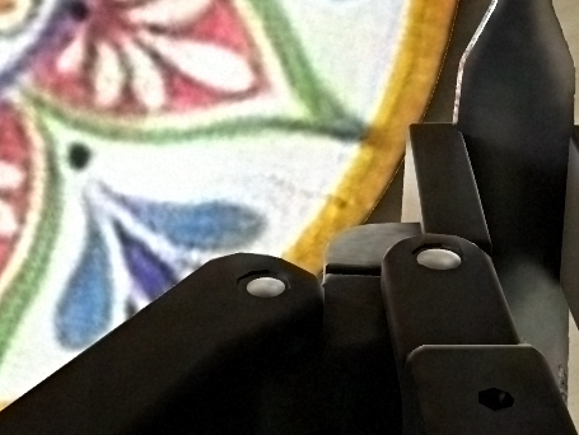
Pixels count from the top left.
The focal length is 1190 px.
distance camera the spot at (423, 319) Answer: 0.114 m
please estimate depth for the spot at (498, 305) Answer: 0.116 m
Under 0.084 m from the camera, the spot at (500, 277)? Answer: no
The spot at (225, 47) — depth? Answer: 0.264 m
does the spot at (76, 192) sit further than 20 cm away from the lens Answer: yes
